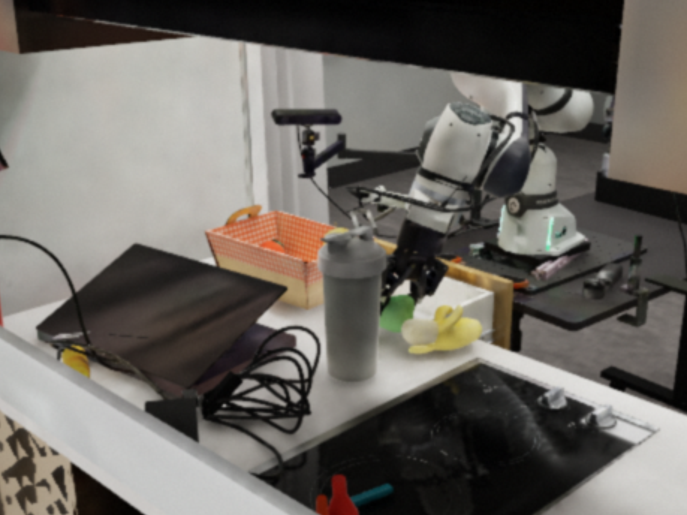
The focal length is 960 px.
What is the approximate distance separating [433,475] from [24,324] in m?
0.807

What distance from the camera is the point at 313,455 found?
1204 mm

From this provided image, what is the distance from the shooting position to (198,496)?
1.037m

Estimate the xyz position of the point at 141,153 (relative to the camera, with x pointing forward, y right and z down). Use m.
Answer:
(1.856, -0.385, -0.198)

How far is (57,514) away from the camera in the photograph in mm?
1341

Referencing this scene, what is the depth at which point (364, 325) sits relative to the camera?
137.3 cm

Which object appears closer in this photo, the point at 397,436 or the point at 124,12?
the point at 124,12

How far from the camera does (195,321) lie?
1.466 m

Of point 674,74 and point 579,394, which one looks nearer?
point 674,74

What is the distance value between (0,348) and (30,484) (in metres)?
0.210

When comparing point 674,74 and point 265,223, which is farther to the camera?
point 265,223

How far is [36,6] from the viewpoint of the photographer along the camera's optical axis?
105.2 centimetres

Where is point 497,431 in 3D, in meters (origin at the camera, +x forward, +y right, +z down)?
(1.254, 0.204, 0.231)

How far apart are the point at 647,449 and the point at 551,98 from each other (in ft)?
3.345

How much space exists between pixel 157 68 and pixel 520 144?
0.729 metres

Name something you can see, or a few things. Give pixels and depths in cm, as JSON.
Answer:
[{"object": "yellow plush toy", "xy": [422, 333], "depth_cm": 147.3}, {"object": "grey shaker bottle", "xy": [350, 331], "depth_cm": 137.2}]

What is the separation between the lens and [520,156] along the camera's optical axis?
150.6cm

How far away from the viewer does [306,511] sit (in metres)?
0.925
